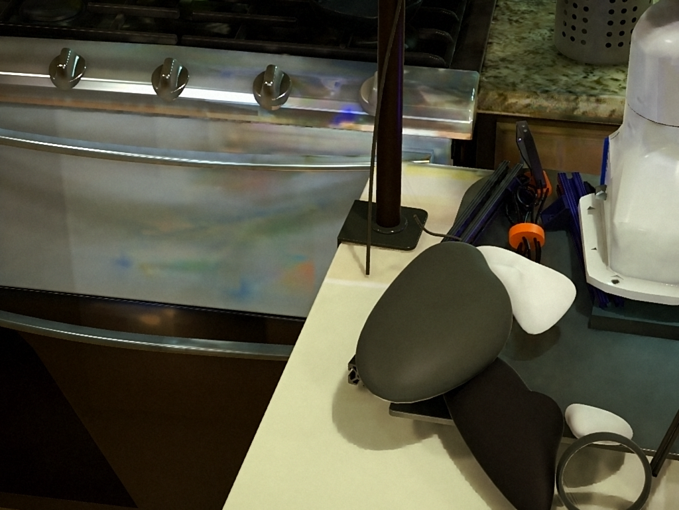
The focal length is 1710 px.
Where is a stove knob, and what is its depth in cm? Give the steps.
Position in the image: (71, 63)
Opposite edges: (54, 85), (78, 54)
Size in the image = √((78 - 54)² + (85 - 54)²) = 39 px
Physical size ≈ 4.8 cm
Distance from the camera = focal length × physical size / size in the image = 1710 × 4.8 / 39 = 210.5 cm
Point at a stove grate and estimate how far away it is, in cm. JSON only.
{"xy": [241, 44], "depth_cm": 211.9}
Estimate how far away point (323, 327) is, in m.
1.71
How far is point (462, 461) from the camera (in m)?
1.54
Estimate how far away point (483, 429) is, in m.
1.51
